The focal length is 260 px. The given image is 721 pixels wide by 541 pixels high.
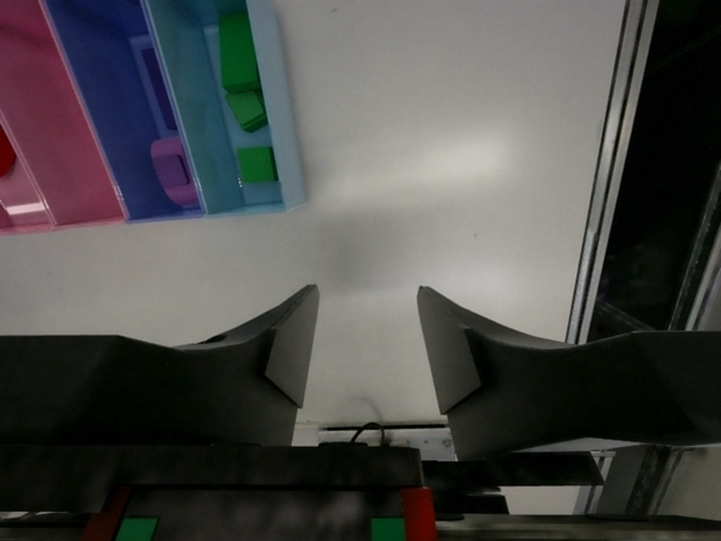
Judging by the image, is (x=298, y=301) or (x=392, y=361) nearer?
(x=298, y=301)

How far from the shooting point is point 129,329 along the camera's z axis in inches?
14.52

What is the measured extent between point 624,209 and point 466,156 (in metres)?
0.671

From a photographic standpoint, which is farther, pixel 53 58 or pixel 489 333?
pixel 53 58

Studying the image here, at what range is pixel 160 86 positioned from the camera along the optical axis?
243 mm

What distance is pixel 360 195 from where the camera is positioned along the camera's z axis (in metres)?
0.287

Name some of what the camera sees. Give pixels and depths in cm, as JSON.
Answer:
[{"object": "small pink container", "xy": [80, 185], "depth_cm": 26.3}, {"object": "large pink container", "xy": [23, 202], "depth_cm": 30.8}]

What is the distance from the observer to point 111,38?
0.228m

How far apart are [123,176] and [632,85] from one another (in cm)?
51.4

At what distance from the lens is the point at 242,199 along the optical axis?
11.37 inches

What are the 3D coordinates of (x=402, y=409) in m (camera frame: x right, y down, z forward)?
(0.063, 0.209, 0.390)

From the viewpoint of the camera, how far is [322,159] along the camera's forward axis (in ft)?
0.905

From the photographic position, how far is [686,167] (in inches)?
23.88

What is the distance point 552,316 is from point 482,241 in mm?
137

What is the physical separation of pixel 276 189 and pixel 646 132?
83.4cm

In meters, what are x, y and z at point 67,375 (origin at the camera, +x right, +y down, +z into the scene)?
(-0.035, 0.013, 0.031)

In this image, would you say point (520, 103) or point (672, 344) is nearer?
point (672, 344)

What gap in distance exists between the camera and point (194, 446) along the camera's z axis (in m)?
0.025
